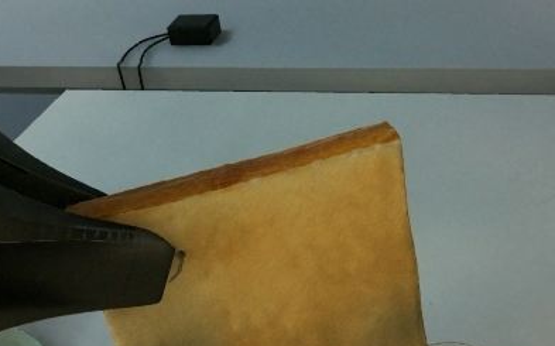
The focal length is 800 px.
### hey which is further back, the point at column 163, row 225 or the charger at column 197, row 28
The charger at column 197, row 28

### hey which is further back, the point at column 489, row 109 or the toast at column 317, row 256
The point at column 489, row 109

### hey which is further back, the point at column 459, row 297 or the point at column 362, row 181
The point at column 459, row 297

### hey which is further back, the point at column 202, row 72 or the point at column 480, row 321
The point at column 202, row 72

